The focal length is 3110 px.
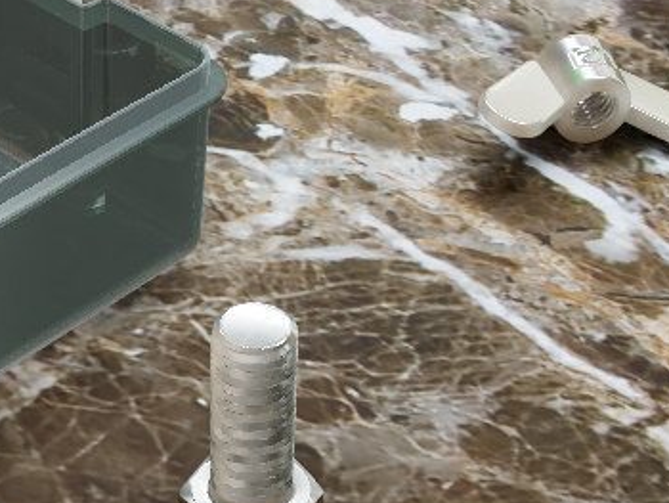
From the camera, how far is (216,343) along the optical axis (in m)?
0.553

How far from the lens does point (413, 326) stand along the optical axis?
2.078 ft

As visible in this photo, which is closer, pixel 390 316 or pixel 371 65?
pixel 390 316

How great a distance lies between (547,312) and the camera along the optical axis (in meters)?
0.638

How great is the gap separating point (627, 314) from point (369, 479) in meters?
0.075

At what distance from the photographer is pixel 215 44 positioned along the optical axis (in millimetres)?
710

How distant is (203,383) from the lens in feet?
2.024

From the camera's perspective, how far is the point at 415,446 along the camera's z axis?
60.4cm

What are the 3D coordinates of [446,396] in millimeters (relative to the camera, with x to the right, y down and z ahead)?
(22, 29, 616)

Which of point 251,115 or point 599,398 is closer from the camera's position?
point 599,398

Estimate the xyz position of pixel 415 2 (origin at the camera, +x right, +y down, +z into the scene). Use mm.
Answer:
(19, -58, 727)

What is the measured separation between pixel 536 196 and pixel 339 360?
71mm

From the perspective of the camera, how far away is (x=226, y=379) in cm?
55.5

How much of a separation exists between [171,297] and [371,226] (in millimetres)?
49

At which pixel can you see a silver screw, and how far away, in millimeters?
(262, 496), 570 millimeters

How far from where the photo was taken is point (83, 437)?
60.3 cm

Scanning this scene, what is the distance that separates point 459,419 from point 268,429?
6.3cm
